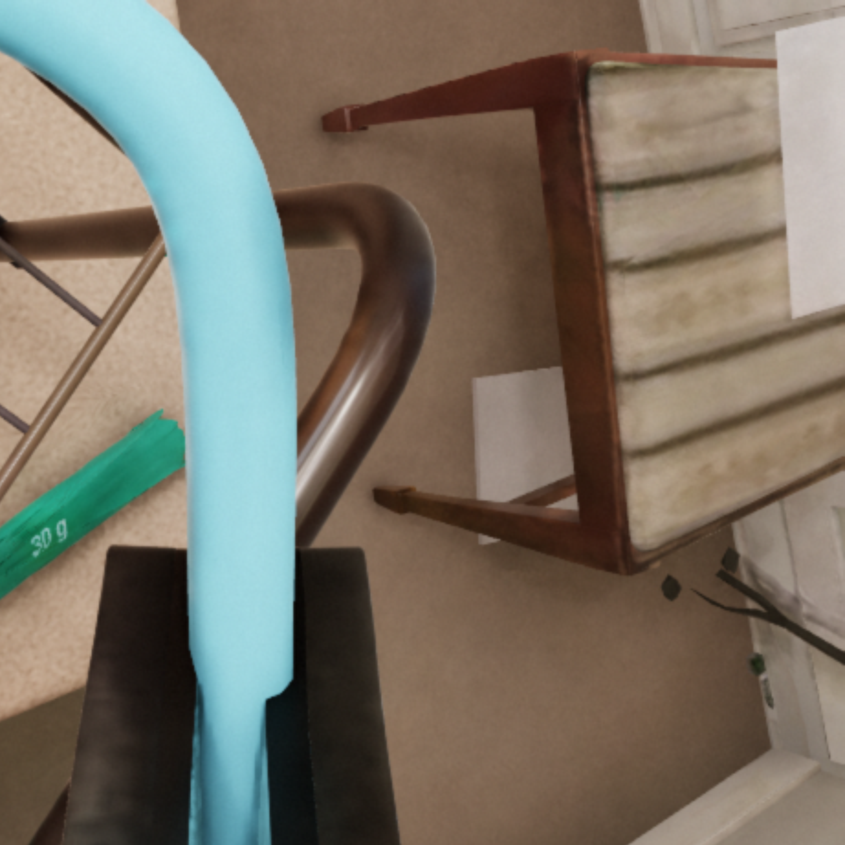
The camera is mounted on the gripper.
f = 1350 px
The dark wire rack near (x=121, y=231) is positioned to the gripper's left.
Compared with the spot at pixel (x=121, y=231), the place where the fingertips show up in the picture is lower.
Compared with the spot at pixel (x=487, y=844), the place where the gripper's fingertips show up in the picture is higher.
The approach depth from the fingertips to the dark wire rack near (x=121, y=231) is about 0.262 m.
